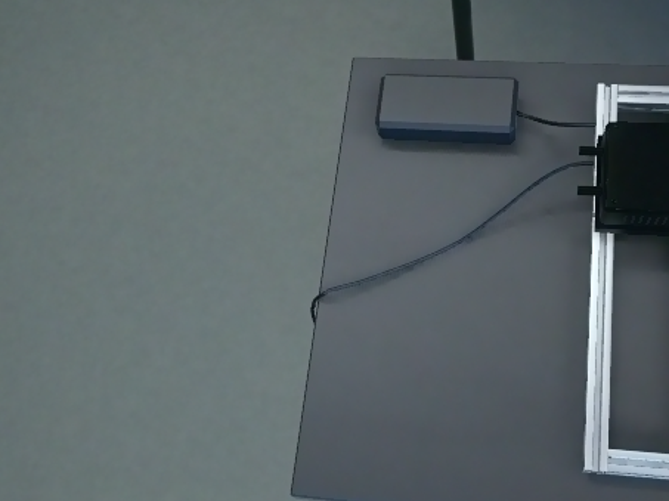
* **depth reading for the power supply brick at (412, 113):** 100.4 cm.
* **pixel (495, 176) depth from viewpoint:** 100.2 cm.
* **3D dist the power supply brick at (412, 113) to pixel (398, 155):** 4.9 cm.
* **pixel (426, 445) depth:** 91.7 cm.
